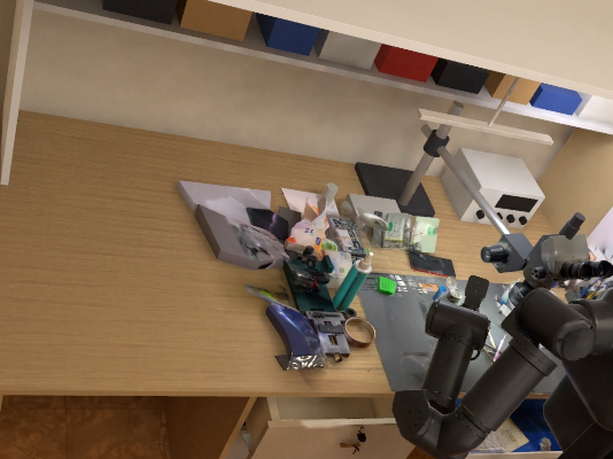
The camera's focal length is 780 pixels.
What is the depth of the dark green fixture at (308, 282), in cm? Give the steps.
Actual size ≈ 16.0 cm
Edges: (306, 245), (311, 310)
Apparent size = √((311 − 306)² + (310 − 245)²) = 65 px
Distance from the camera = focal length × actual size ÷ apparent size = 780 × 16.0 ÷ 65 = 192.0 cm
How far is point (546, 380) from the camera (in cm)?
207.3
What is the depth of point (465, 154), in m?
2.47
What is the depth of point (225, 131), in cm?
224.9
